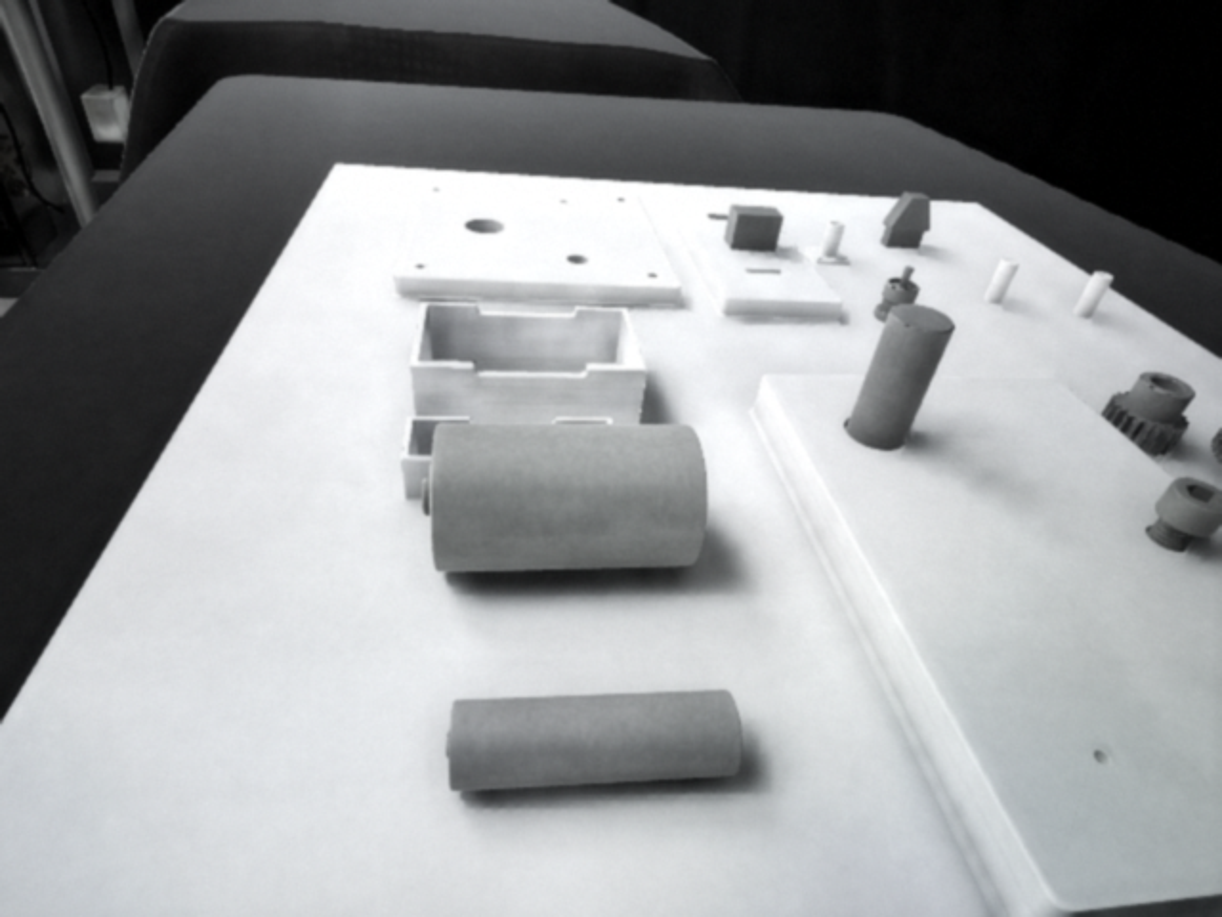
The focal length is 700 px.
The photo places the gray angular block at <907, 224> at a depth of 35.2 centimetres.
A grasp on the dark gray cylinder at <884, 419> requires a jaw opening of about 1.6 centimetres.
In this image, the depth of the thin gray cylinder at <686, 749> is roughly 11.9 centimetres.
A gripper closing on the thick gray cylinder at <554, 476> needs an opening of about 3.2 centimetres.
